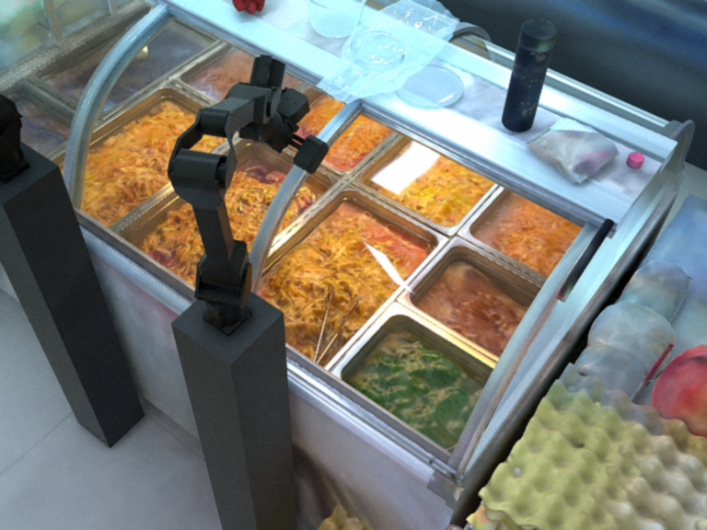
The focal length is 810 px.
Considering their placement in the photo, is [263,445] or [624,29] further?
[624,29]

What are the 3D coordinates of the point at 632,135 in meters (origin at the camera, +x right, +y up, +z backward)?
(0.553, 0.256, -1.606)

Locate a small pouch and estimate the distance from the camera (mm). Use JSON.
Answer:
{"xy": [582, 146], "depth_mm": 1533}

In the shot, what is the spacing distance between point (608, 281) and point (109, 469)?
1.492 m

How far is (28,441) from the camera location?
7.893 feet

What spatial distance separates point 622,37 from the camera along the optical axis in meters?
3.091

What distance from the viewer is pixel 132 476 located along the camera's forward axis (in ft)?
7.697

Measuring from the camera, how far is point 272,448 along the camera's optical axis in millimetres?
1743

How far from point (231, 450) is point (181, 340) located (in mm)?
338

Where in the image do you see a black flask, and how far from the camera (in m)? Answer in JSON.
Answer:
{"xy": [529, 64], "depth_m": 1.479}

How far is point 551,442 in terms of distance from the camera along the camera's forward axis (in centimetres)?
140.0

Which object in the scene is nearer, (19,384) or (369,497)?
(369,497)

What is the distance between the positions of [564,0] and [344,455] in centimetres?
218.0

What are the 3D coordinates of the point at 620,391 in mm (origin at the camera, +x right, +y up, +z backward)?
(481, -228, -1464)

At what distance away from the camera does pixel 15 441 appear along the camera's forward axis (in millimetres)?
2405

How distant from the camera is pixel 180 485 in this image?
91.84 inches

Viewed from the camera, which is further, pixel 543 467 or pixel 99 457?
pixel 99 457

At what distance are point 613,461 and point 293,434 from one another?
740 mm

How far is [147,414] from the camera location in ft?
8.115
